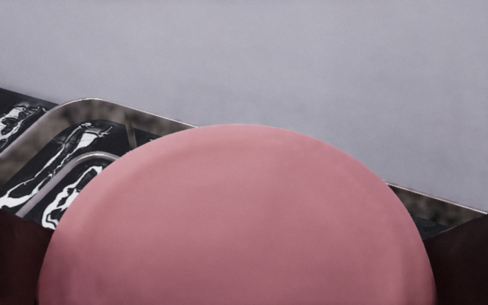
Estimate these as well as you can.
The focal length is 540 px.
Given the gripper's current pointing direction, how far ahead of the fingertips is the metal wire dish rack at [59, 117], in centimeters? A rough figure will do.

Roughly 16 centimeters.

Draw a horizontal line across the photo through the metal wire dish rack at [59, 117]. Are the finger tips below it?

Yes.

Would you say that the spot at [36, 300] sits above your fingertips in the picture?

No.

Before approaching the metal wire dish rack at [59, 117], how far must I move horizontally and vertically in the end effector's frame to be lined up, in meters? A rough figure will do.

Left by 0.09 meters and down by 0.04 meters.

